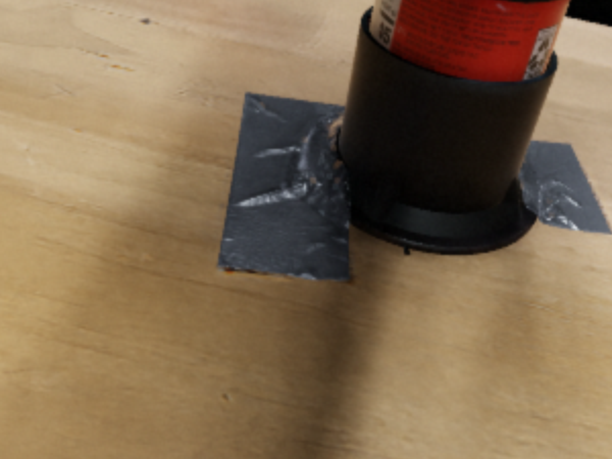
### Of the silver duct tape strip at (278, 221) and point (115, 362), is the latter farther from the camera?
nope

### the depth at point (264, 417)?
about 223 mm

### need distance point (21, 343) to the silver duct tape strip at (278, 221)
about 102 mm

### From where this photo was taken, how far away is the black holder at (425, 125)?
about 269 mm

### If you stretched a string from the black holder at (425, 125) straight to point (68, 125), how long would it be?
about 154 mm

### What's the distance to point (151, 360) from the camera position?
about 233 mm

### Along the viewing direction, how far away is point (21, 343)?
about 232 mm

### What distance separates point (451, 284) from the camera?
about 277 mm

